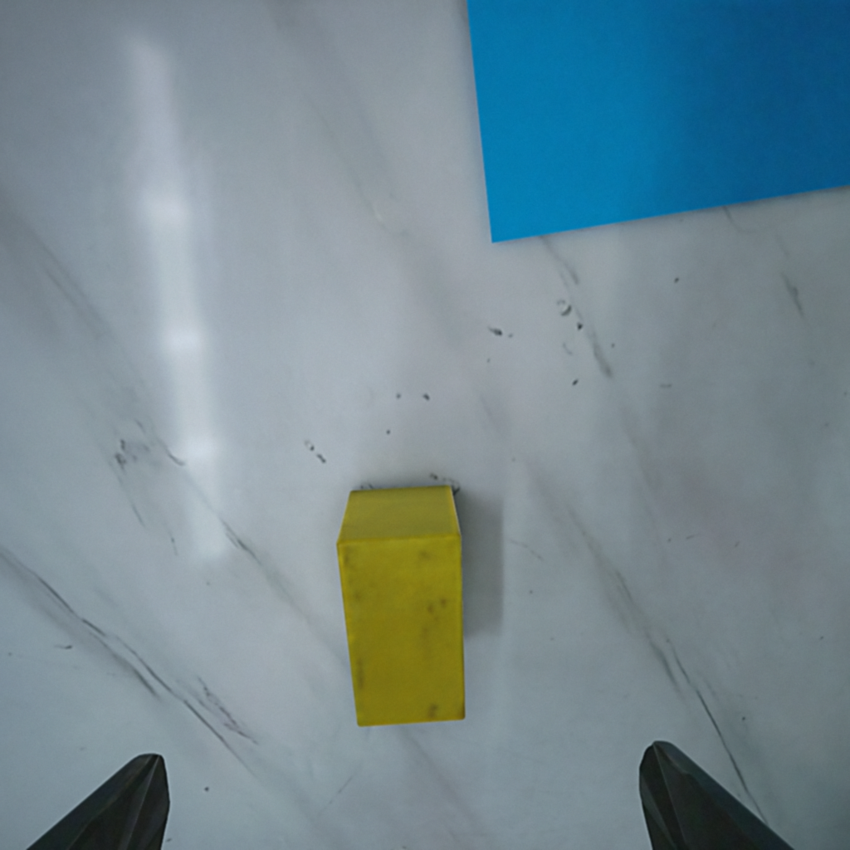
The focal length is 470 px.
How far are the pincers' tips from the yellow box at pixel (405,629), in metres? -> 0.036 m.
How far are the pincers' tips from the spot at pixel (294,734), in metres? -> 0.102 m.
How far are the pincers' tips from the spot at pixel (340,79), in metres? -> 0.146 m.
How far are the pincers' tips from the spot at pixel (27,241), in metres? -> 0.147 m.
